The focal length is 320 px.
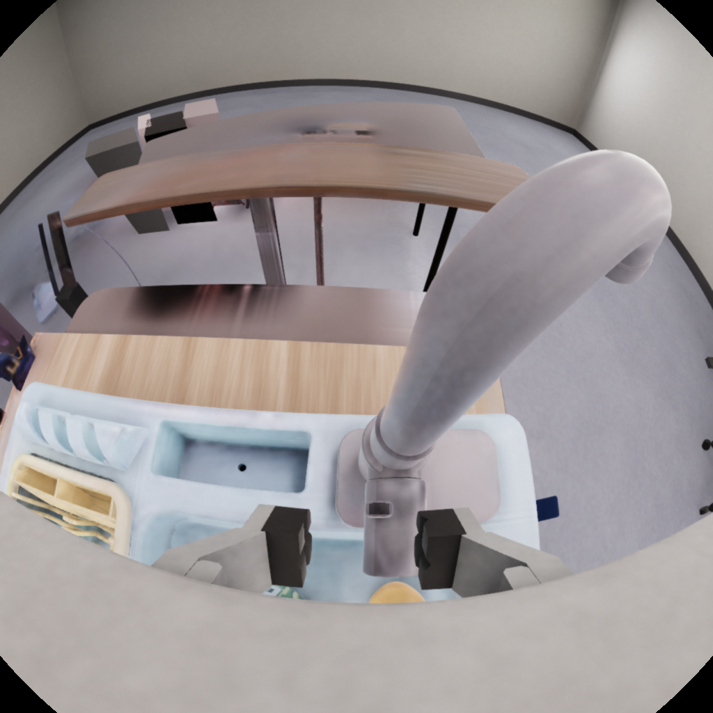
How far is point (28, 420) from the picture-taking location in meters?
0.137

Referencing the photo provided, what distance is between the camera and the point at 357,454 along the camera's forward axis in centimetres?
15.6

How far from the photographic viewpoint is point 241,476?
19.2 cm

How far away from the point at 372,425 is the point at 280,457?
0.103m

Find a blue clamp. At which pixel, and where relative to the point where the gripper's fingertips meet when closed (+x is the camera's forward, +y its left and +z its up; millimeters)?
(9, 366), offset (139, 424, 39)

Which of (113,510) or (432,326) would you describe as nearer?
(432,326)

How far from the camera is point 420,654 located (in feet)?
0.079

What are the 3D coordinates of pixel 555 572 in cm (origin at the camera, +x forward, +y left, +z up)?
(4.3, -3.8, -4.1)

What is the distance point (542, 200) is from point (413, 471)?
103mm

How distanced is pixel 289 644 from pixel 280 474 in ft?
0.589

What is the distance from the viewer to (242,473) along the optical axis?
193 mm

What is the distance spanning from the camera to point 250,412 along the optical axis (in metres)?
0.176

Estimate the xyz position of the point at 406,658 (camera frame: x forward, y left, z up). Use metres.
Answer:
(0.024, -0.006, -0.033)

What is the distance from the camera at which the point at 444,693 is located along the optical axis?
0.018 m

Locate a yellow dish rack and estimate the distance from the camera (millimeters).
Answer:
(105, 507), 165 millimeters

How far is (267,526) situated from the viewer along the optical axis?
0.228 ft

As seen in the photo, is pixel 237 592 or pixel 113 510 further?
pixel 113 510

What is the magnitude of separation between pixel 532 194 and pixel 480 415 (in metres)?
0.167

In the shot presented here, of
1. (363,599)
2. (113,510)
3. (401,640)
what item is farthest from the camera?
(363,599)
